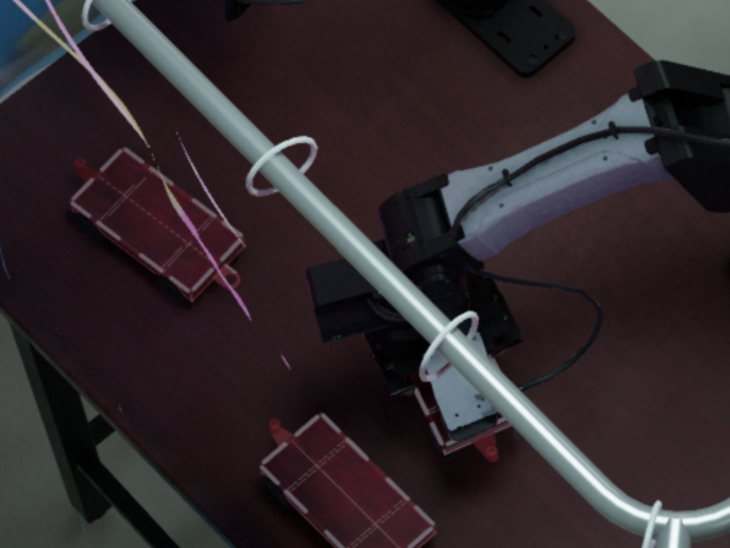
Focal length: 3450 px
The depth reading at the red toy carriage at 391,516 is 2.96 m.
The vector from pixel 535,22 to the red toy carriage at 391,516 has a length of 0.53 m.
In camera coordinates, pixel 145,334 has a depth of 3.10 m.
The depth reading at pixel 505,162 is 2.73 m.
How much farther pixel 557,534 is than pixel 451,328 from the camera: 0.95 m.
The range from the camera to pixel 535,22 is 3.22 m.
